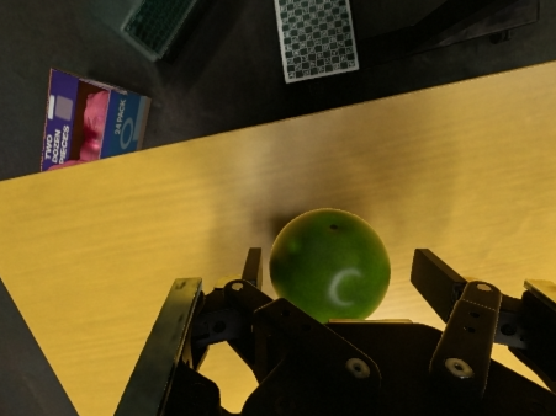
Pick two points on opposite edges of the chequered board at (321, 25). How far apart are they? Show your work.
True size: about 20.4 cm
Endpoints: (277, 32), (356, 20)
Size in the image = sqrt((356 - 277)^2 + (32 - 20)^2) = 80 px
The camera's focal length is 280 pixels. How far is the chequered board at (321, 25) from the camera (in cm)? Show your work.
Depth = focal length * true size / size in the image = 280 * 20.4 / 80 = 71.4 cm
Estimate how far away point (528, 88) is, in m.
0.164
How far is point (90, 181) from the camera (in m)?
0.179
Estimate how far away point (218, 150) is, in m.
0.174
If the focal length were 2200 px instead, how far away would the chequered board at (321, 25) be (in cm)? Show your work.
Depth = focal length * true size / size in the image = 2200 * 20.4 / 80 = 561.0 cm
